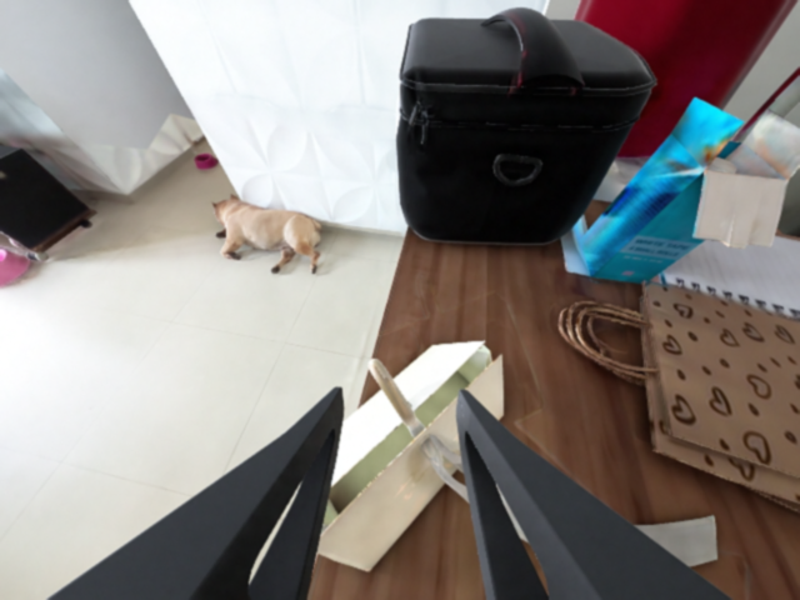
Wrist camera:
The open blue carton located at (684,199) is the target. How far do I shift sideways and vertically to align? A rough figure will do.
right: 21 centimeters / up: 7 centimeters
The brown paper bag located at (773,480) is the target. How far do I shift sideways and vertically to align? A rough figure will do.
right: 24 centimeters / down: 9 centimeters
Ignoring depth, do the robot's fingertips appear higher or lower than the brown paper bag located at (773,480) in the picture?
higher
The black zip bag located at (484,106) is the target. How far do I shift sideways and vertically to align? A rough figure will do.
right: 6 centimeters / up: 13 centimeters
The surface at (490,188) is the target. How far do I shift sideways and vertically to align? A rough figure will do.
right: 8 centimeters / up: 8 centimeters
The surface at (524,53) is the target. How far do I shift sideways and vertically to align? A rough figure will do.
right: 8 centimeters / up: 16 centimeters
